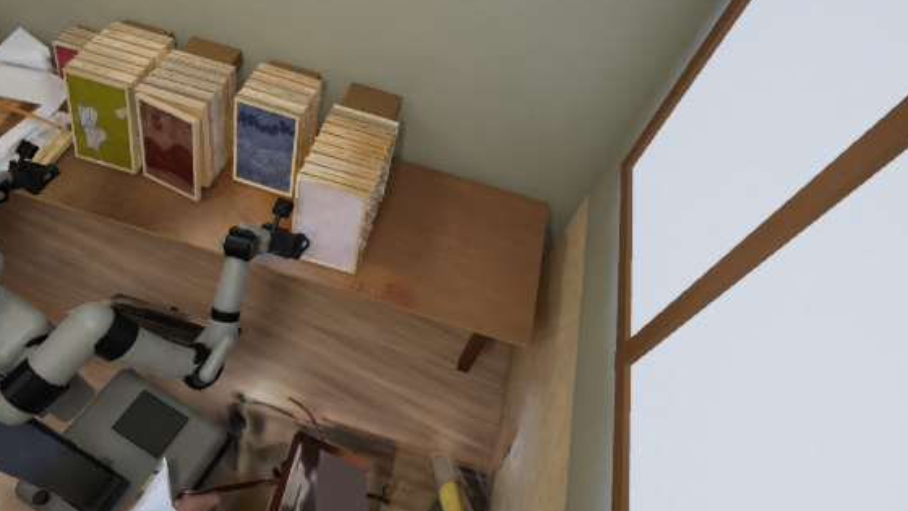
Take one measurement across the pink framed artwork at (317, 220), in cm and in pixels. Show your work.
Actual size: about 20.8 cm
Endpoints: (293, 216), (363, 230)
Apparent size = sqrt((363 - 293)^2 + (230 - 216)^2) = 71 px
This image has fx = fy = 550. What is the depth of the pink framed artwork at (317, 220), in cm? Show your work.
Distance from the camera = focal length * actual size / apparent size = 550 * 20.8 / 71 = 161.1 cm
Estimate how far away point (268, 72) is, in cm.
172.6
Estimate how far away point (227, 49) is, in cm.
176.7
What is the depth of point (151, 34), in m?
1.757
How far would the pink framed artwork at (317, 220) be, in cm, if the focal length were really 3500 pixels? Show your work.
Distance from the camera = focal length * actual size / apparent size = 3500 * 20.8 / 71 = 1025.4 cm
